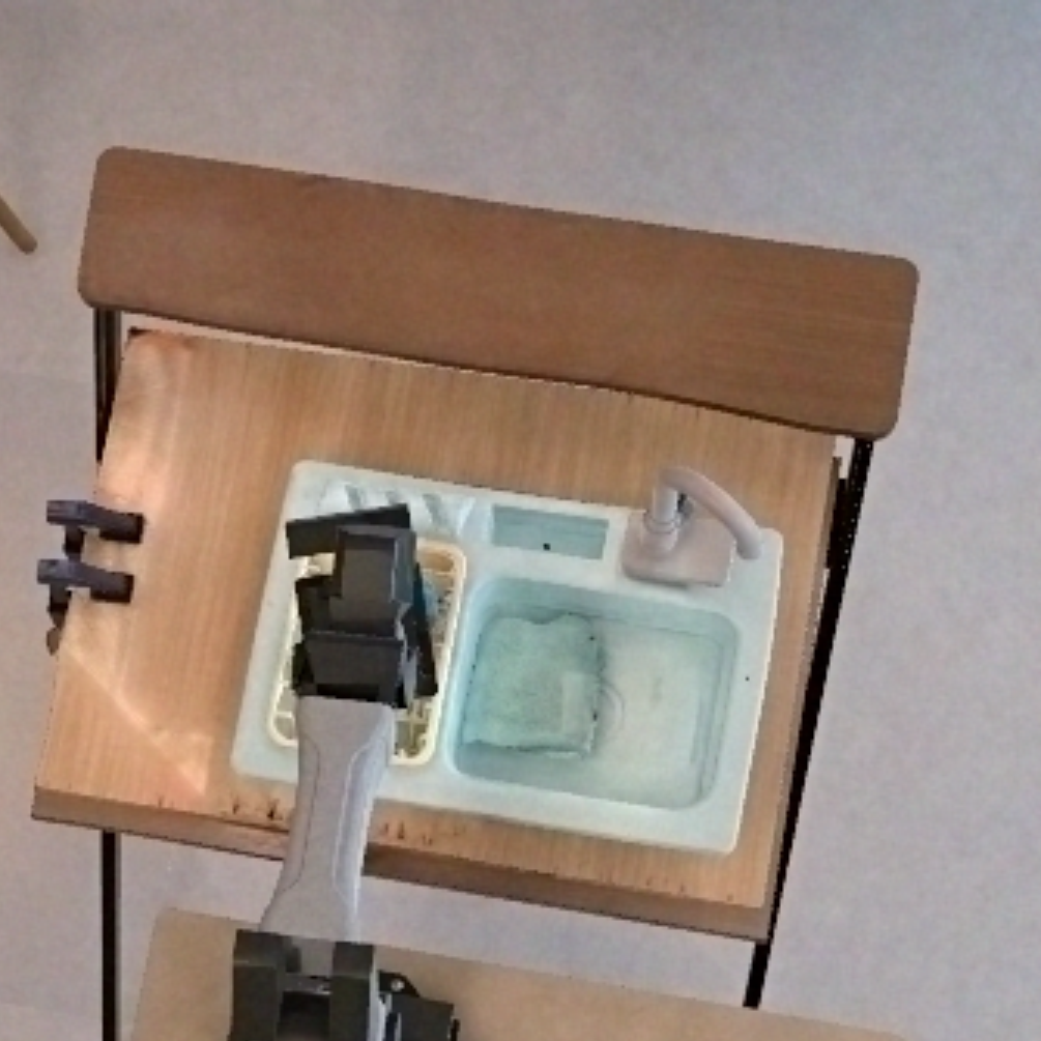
Let's figure out how wide the teal cloth is.
~0.3 ft
If I'm looking through this camera, how far away is the toy sink basin?
~7.5 ft
